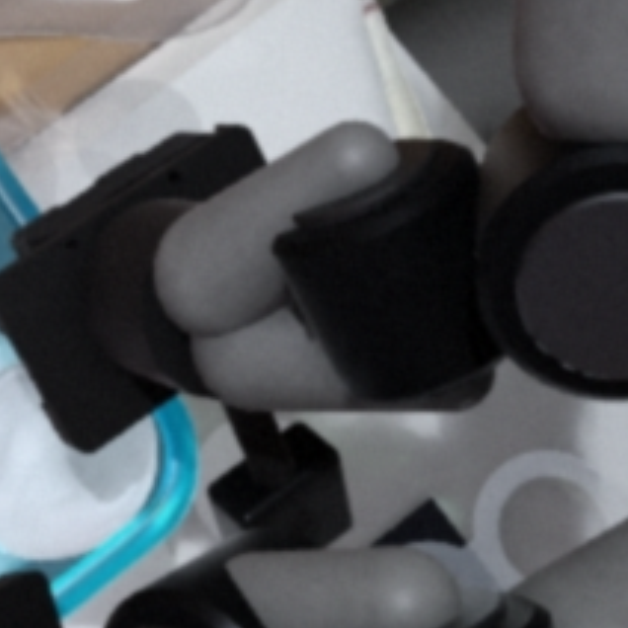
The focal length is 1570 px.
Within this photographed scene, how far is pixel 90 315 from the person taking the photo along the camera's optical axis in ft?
1.568

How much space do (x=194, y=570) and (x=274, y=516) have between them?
0.111 m

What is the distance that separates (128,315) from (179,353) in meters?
0.018

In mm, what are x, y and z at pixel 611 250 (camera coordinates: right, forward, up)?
(65, 353, 14)

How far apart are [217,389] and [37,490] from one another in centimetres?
13.8

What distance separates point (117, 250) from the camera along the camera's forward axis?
0.465 m

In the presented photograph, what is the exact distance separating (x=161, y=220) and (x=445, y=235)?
0.102 meters

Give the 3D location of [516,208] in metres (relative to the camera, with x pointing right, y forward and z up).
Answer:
(0.045, 0.355, 0.023)

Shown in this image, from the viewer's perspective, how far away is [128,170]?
20.04 inches

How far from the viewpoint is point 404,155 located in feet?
1.345

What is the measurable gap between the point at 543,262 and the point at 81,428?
0.186 metres

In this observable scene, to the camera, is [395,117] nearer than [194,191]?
No

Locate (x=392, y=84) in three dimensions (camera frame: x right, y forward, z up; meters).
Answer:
(0.038, 0.762, 0.111)

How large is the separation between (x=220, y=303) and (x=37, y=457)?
162 millimetres

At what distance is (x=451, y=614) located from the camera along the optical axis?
36.6 centimetres

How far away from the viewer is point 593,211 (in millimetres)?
349

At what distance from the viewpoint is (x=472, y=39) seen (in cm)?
139.2

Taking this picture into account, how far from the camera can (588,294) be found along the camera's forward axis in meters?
0.358

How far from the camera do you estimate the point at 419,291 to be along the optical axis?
1.292ft
